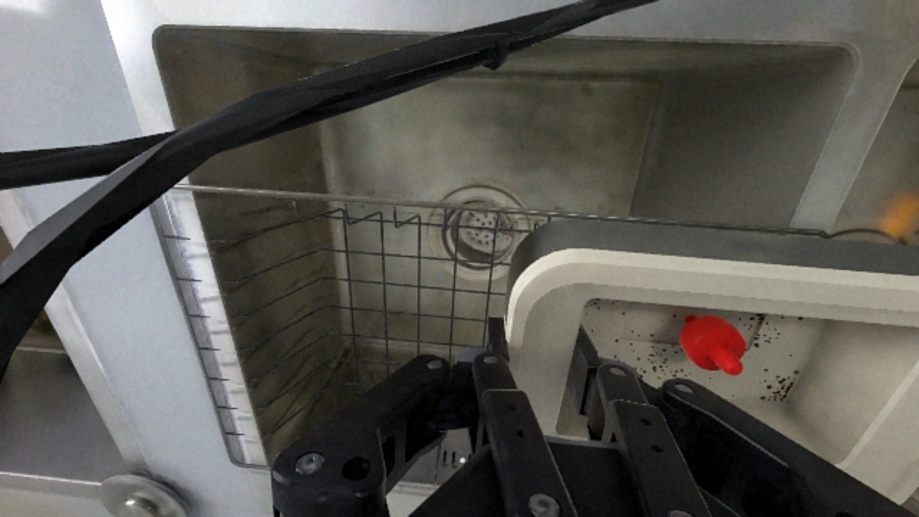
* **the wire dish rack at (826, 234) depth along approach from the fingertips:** 49 mm
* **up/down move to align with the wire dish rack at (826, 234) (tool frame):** Up: 42 mm
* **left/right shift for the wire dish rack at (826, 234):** Right: 159 mm
